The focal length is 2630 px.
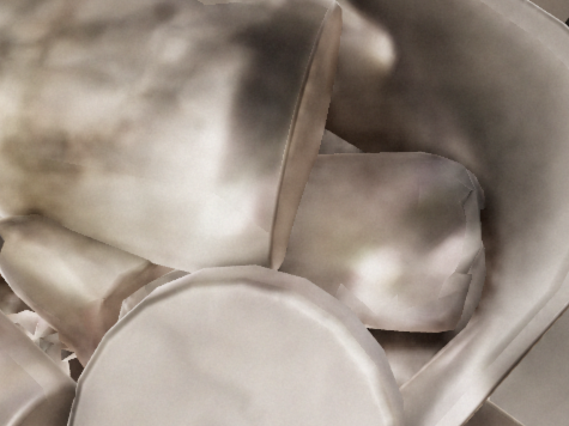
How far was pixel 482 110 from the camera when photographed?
330 mm

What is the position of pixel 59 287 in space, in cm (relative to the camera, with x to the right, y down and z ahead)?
(-2.8, 0.9, 32.2)

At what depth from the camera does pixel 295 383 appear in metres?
0.30

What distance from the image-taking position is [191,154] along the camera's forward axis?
1.010ft

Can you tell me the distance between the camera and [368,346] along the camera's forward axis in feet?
1.00

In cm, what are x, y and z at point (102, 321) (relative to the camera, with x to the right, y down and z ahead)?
(-2.3, 1.3, 32.5)

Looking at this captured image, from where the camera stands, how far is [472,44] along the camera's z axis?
32.0 centimetres

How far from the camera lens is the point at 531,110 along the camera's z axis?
0.32 metres

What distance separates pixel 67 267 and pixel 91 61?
0.085 feet

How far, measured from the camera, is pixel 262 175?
0.31m

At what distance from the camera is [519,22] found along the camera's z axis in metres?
0.31

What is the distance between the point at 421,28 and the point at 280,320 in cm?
4.4

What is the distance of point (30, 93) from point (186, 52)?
0.02 meters

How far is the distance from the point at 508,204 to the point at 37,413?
0.07 metres

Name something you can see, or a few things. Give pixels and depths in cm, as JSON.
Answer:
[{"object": "round metal disc", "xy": [274, 405], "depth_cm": 30.4}]
